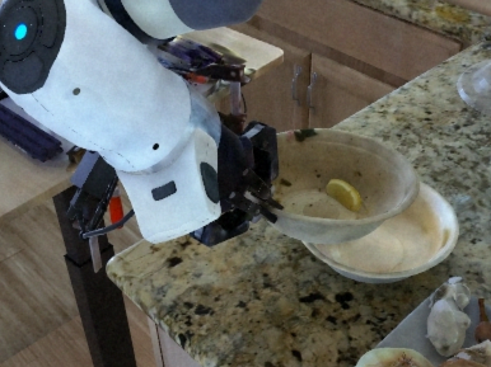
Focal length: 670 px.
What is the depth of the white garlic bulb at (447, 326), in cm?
77.9
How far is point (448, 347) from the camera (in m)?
0.738
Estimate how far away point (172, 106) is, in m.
0.491
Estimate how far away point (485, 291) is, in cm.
83.6
